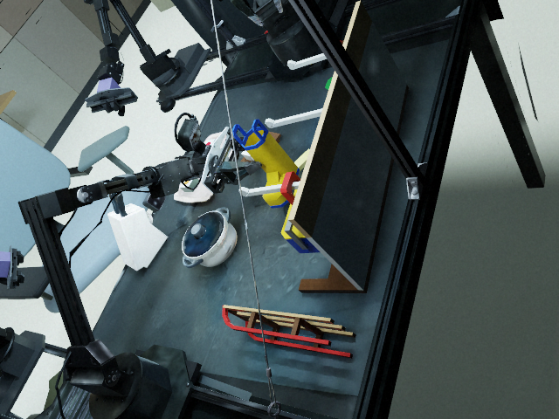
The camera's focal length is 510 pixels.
What is the true 3D distance from the round container at (x=219, y=246) to the rack at (x=334, y=221)?
(A) 346 millimetres (B) 591 millimetres
(A) 346 millimetres
Quick one: depth of the rack at (x=334, y=221)?
(A) 1107 millimetres (B) 774 millimetres
(B) 774 millimetres
distance from camera to the round container at (x=219, y=246)?
(A) 655 millimetres (B) 410 millimetres (C) 1045 millimetres
(C) 1045 millimetres
Compare the spot at (x=399, y=43) with the spot at (x=439, y=152): which one is closer to the camera?
(A) the spot at (x=399, y=43) (B) the spot at (x=439, y=152)
(B) the spot at (x=439, y=152)
Guess how far the dark blue pot lid at (x=211, y=230) is from the lens.
(A) 1054 millimetres (B) 1801 millimetres
(A) 1054 millimetres
I'm wondering how far the dark blue pot lid at (x=211, y=230) is from the boot at (x=255, y=147).
(A) 418 millimetres (B) 810 millimetres (C) 216 millimetres (D) 1567 millimetres
(C) 216 millimetres
Depth reading at the boot at (x=255, y=147)?
(A) 1593 millimetres (B) 943 millimetres
(B) 943 millimetres
